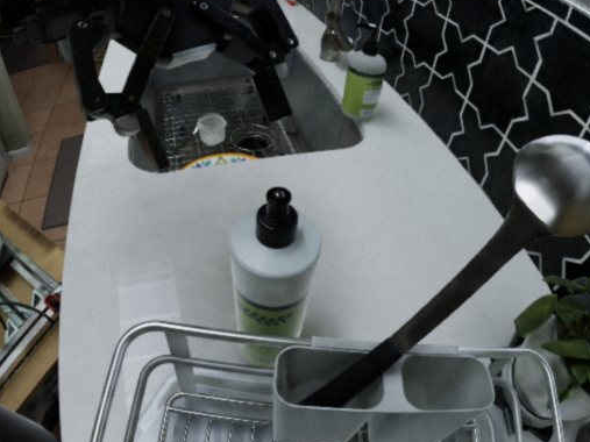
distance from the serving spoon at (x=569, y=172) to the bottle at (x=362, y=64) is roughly 18.8 inches
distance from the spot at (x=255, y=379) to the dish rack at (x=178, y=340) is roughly 4.6 inches
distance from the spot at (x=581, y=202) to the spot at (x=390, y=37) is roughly 27.4 inches
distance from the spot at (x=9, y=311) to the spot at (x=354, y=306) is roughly 23.3 inches
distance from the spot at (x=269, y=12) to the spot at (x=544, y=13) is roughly 15.6 inches
